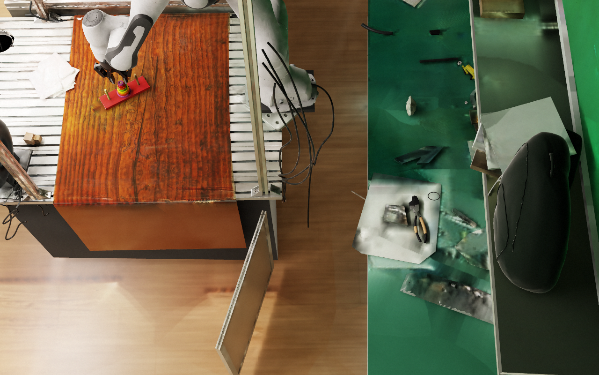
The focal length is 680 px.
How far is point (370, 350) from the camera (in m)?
2.114
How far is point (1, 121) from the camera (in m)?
2.264
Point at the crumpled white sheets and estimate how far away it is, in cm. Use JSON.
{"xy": [63, 68], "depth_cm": 255.1}
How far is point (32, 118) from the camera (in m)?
2.479
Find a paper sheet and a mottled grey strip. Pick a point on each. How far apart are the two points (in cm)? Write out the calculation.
Paper sheet: pixel (410, 250), depth ≈ 225.3 cm
Mottled grey strip: pixel (443, 288), depth ≈ 218.4 cm
Offset across the image ≈ 15.1 cm
Depth offset = 225.3 - 218.4 = 6.9 cm
Straight-line distance = sqrt(offset across the image^2 + depth offset^2) = sqrt(15.1^2 + 6.9^2) = 16.6 cm
